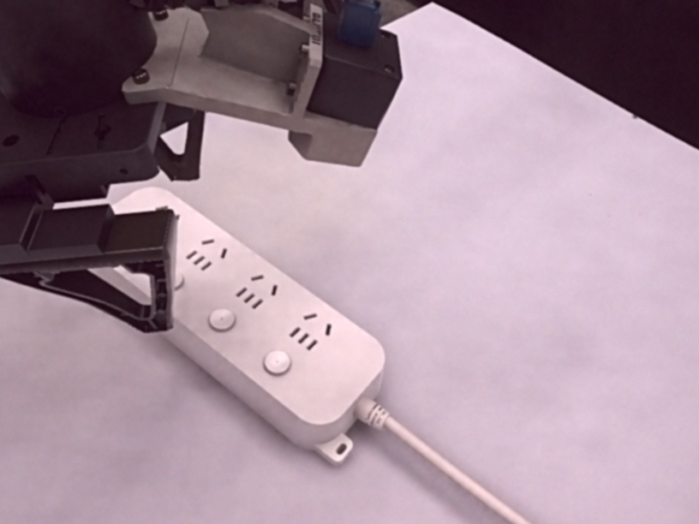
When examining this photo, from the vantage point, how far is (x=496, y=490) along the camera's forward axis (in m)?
0.34

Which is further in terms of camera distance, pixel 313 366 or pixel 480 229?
pixel 480 229

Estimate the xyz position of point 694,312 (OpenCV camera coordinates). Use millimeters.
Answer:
(246, 36, 442)

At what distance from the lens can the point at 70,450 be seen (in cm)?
32.4

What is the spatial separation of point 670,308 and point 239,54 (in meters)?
0.36

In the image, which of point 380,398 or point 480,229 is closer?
point 380,398

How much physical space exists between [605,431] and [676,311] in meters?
0.12

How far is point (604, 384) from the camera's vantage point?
39.3 centimetres

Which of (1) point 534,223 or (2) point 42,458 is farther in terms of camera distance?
(1) point 534,223

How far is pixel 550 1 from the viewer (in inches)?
66.35

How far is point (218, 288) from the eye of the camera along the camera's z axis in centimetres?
36.6

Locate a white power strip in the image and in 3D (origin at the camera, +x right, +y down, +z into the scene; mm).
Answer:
(336, 378), at (-7, 64, 338)

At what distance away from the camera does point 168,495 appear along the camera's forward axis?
316 millimetres

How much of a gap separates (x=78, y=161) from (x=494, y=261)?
0.32 meters

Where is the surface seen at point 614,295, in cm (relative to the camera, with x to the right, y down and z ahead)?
(19.0, 2.4, 44.3)

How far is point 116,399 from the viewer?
346mm

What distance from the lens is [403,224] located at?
46.2 centimetres

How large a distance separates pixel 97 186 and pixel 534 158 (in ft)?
1.36
